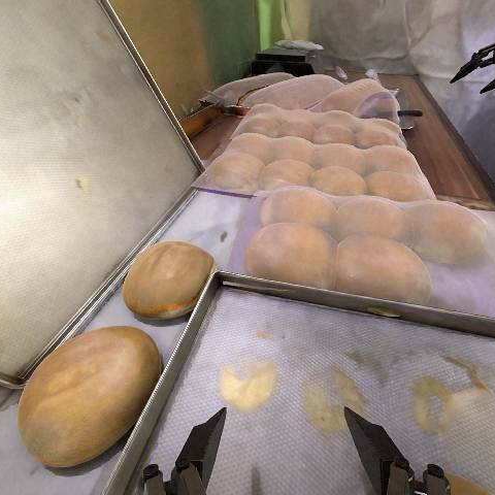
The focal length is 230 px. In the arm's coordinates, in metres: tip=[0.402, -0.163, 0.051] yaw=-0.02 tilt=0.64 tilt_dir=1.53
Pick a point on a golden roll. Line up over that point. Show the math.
Golden roll: pixel (160, 287)
Going straight down, the gripper lands at: (281, 420)
Gap right in the picture ≈ -0.143 m
Gap up in the picture ≈ 0.123 m
Picture right, in the arm's axes = (cos(yaw), sin(yaw)) = (cos(-0.02), sin(-0.02)) = (1.000, -0.020)
Picture up, in the arm's axes = (-sin(yaw), cos(yaw)) = (0.020, 1.000)
Move = gap right × picture right + gap up × picture up = -0.143 × (1.000, -0.020) + 0.123 × (0.020, 1.000) = (-0.141, 0.126) m
New position = tip + move = (0.402, -0.163) + (-0.141, 0.126) = (0.261, -0.037) m
Length of the move = √((-0.141)² + 0.126²) = 0.189 m
Lined up before the move (within 0.02 m)? 0.189 ≥ 0.02, so no
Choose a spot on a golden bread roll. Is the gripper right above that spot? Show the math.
Golden bread roll: pixel (90, 399)
Going straight down, the gripper lands at: (281, 420)
Gap right in the picture ≈ -0.166 m
Gap up in the picture ≈ 0.010 m
Picture right, in the arm's axes = (cos(yaw), sin(yaw)) = (cos(-0.02), sin(-0.02)) = (1.000, -0.020)
Picture up, in the arm's axes = (-sin(yaw), cos(yaw)) = (0.020, 1.000)
Move = gap right × picture right + gap up × picture up = -0.166 × (1.000, -0.020) + 0.010 × (0.020, 1.000) = (-0.166, 0.013) m
New position = tip + move = (0.402, -0.163) + (-0.166, 0.013) = (0.236, -0.150) m
Length of the move = √((-0.166)² + 0.013²) = 0.167 m
Lined up (within 0.02 m)? 0.167 ≥ 0.02, so no
